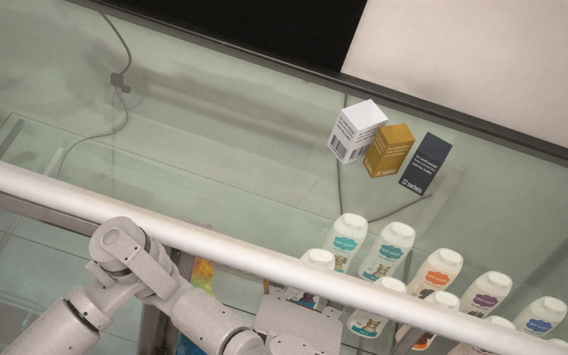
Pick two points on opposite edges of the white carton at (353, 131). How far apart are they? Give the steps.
Physical size ≈ 13.6 cm
Edges: (336, 157), (373, 102)
Size in the image = √((373 − 336)² + (157 − 102)²) = 66 px
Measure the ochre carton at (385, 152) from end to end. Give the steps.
Physical size ≈ 12.8 cm
Edges: (372, 177), (402, 123)
Size in the image = √((402 − 372)² + (177 − 123)²) = 62 px
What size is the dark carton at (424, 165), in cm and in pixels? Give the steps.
Physical size ≈ 12.5 cm
Edges: (410, 190), (440, 138)
Size in the image = √((440 − 410)² + (190 − 138)²) = 60 px
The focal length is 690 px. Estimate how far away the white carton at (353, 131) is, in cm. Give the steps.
Depth = focal length × physical size / size in the image = 690 × 13.6 / 66 = 142.2 cm
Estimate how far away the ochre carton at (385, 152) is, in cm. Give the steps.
Depth = focal length × physical size / size in the image = 690 × 12.8 / 62 = 142.5 cm
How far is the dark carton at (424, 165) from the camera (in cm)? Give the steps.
Depth = focal length × physical size / size in the image = 690 × 12.5 / 60 = 143.8 cm
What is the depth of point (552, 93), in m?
1.490
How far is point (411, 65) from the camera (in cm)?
152.4
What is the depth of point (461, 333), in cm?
122.4
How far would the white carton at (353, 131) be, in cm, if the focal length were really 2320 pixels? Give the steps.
Depth = focal length × physical size / size in the image = 2320 × 13.6 / 66 = 478.1 cm
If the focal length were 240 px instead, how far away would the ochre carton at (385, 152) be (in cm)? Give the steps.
Depth = focal length × physical size / size in the image = 240 × 12.8 / 62 = 49.5 cm
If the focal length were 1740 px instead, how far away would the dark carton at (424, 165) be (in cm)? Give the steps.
Depth = focal length × physical size / size in the image = 1740 × 12.5 / 60 = 362.5 cm
